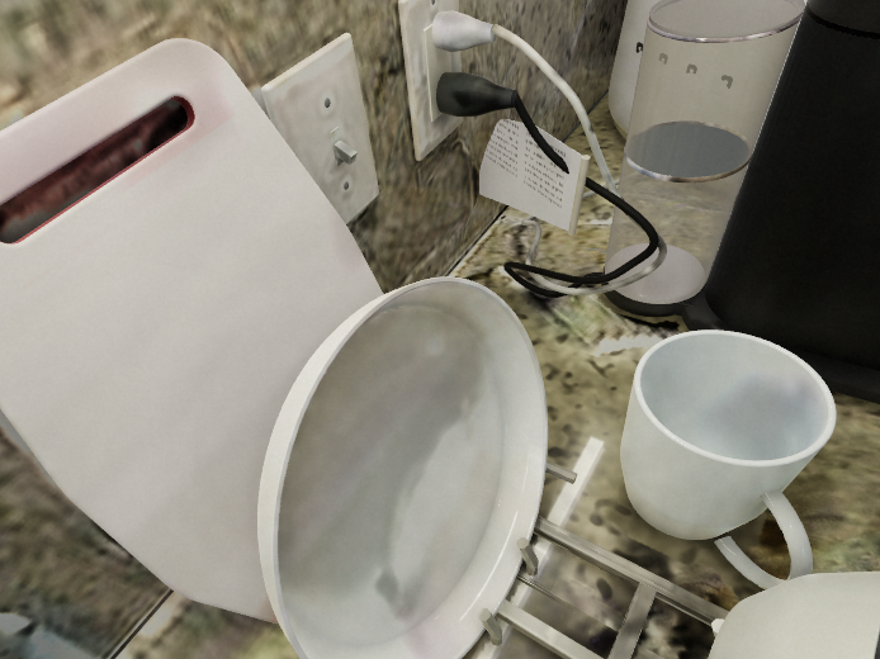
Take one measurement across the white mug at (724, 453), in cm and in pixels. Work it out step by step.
Actual span ≈ 12.4 cm
Edge pixels: (711, 538), (744, 334)
Span in the image = √((744 − 711)² + (538 − 334)²) = 207 px
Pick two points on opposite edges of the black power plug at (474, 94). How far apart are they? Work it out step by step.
Actual span ≈ 6.1 cm
Edge pixels: (436, 94), (514, 94)
Span in the image = 514 − 436 = 78 px
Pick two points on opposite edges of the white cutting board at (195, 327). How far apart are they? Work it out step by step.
Actual span ≈ 20.6 cm
Edge pixels: (31, 449), (342, 219)
Span in the image = √((342 − 31)² + (449 − 219)²) = 387 px
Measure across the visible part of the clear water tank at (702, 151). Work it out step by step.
Actual span ≈ 8.5 cm
Edge pixels: (629, 125), (746, 167)
Span in the image = √((746 − 629)² + (167 − 125)²) = 124 px
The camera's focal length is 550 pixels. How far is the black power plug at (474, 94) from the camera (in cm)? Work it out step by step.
Distance from the camera = focal length × actual span ÷ span in the image = 550 × 6.1 ÷ 78 = 43.0 cm
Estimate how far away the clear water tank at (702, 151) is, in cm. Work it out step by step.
Distance from the camera = focal length × actual span ÷ span in the image = 550 × 8.5 ÷ 124 = 37.7 cm
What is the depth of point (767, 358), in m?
0.316
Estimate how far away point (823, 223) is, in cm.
34.8
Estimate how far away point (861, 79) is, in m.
0.293
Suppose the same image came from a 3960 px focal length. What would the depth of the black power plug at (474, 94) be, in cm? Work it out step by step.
Distance from the camera = focal length × actual span ÷ span in the image = 3960 × 6.1 ÷ 78 = 309.7 cm
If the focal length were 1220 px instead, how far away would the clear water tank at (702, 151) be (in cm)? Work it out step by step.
Distance from the camera = focal length × actual span ÷ span in the image = 1220 × 8.5 ÷ 124 = 83.6 cm
